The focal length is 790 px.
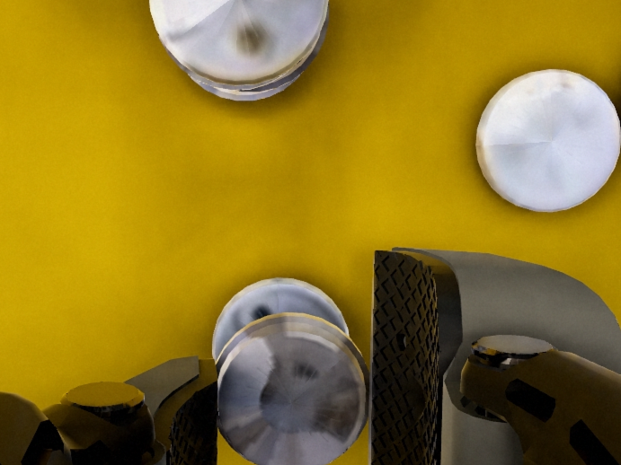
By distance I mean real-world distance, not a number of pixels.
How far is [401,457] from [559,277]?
0.032 metres

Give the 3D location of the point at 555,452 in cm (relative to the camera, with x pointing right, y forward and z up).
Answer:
(1.9, 6.2, -1.7)

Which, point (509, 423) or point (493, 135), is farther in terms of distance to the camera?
point (493, 135)

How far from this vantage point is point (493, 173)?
0.146 m

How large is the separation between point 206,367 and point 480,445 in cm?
5.0

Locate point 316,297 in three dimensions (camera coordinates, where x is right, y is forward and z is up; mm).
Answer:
(1, 147, -12)

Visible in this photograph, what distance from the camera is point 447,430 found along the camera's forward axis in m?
0.082

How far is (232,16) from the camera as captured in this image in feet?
0.370

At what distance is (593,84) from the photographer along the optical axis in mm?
145

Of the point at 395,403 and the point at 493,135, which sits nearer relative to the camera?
the point at 395,403

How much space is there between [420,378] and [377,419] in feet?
0.047

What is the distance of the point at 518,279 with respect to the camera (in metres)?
0.090

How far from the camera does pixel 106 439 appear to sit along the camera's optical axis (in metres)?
0.068

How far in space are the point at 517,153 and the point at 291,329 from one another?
5.5 cm

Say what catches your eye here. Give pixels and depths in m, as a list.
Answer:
- silvery-grey round disc [272, 364]: 0.122 m

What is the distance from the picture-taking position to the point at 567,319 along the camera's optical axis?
86 millimetres

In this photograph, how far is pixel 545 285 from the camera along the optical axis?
8.9cm

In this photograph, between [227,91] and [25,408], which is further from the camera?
[227,91]
